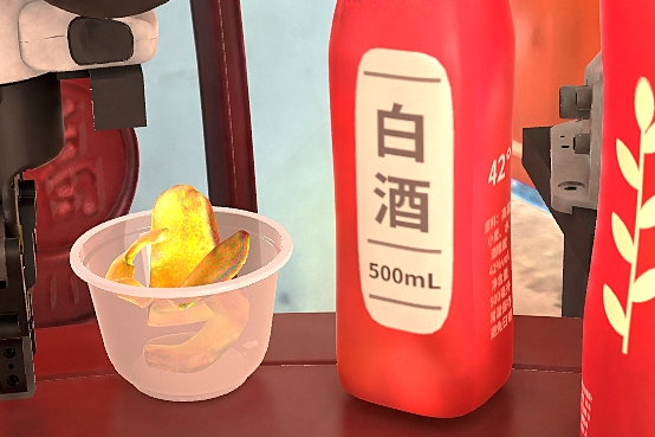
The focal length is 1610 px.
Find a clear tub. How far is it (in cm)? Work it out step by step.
Pixel: (153, 346)
Endpoints: (94, 309), (274, 299)
Span in pixels = √((274 - 94)² + (309 - 299)²) = 180 px
Real span ≈ 9.5 cm
Depth = focal length · real span / span in pixels = 1610 · 9.5 / 180 = 85.0 cm
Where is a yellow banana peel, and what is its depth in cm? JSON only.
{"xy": [186, 219], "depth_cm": 89.4}
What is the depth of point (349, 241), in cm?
80.4
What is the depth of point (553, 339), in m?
0.90
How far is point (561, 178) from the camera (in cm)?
104.7
